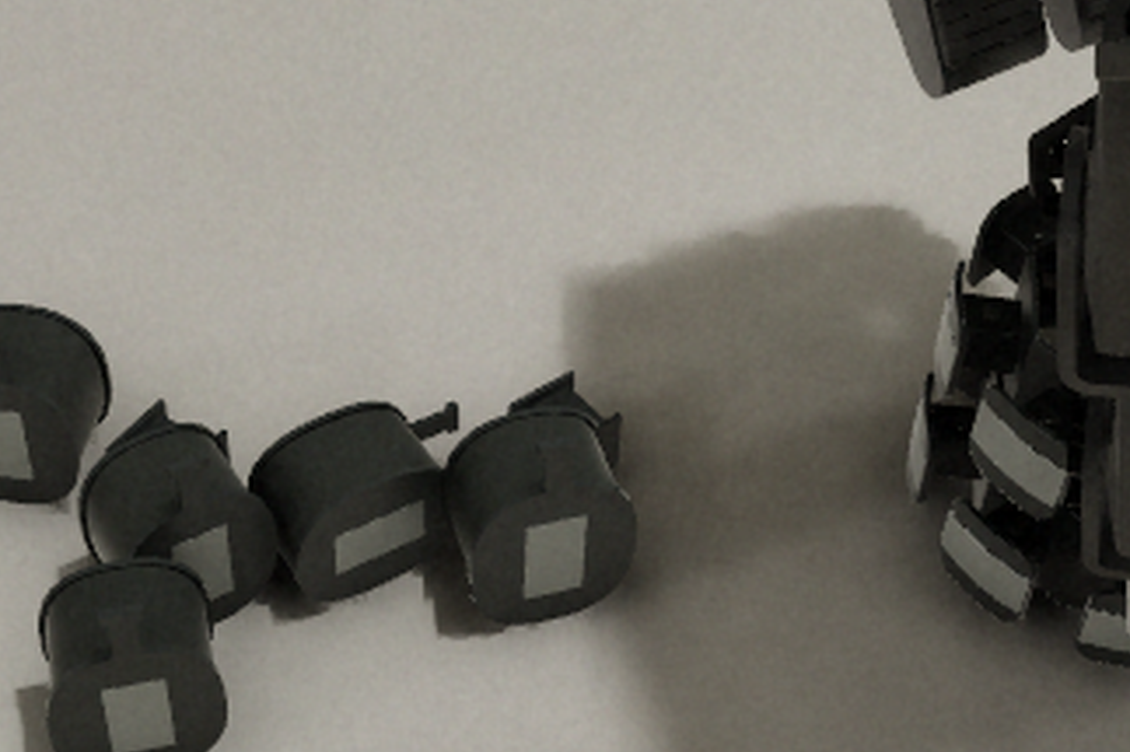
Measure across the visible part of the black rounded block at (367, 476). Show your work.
Actual size ≈ 3.4 cm
Edge pixels: (334, 409), (412, 566)
Size in pixels = √((412 − 334)² + (566 − 409)²) = 175 px
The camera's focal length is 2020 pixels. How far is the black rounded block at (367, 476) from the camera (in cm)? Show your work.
Distance = focal length × actual size / size in pixels = 2020 × 3.4 / 175 = 39.2 cm
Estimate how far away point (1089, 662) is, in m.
0.381
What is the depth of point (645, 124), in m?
0.486
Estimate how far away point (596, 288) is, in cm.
44.2
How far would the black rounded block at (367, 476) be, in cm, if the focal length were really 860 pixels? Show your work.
Distance = focal length × actual size / size in pixels = 860 × 3.4 / 175 = 16.7 cm
